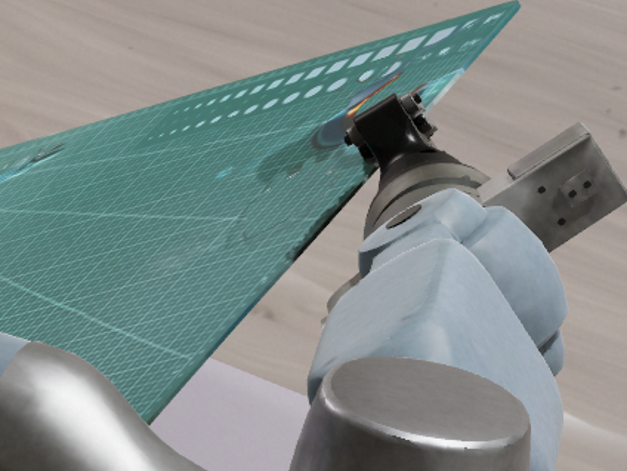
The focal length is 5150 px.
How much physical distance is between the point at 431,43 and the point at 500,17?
4.7 cm

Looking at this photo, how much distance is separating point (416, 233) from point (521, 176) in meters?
0.100

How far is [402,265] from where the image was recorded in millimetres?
2215

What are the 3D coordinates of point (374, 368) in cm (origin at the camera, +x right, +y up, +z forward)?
(2.4, -5.1, 199.2)

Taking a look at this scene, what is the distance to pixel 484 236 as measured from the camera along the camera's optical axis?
229.1cm

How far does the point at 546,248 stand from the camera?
2380 mm

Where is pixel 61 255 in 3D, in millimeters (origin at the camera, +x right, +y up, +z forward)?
(-134, -11, 2735)

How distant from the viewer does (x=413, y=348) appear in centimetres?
210.1

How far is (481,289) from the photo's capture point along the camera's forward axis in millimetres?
2193

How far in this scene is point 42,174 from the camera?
2.891m

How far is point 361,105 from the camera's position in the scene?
2.667m

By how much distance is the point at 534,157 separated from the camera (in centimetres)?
238.3

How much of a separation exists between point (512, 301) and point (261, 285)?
0.248 m

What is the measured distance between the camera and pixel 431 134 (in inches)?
99.93

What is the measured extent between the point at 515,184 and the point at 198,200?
13.70 inches

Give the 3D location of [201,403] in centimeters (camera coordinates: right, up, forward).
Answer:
(-6.4, -9.6, 294.6)

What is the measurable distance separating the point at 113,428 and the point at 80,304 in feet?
2.166
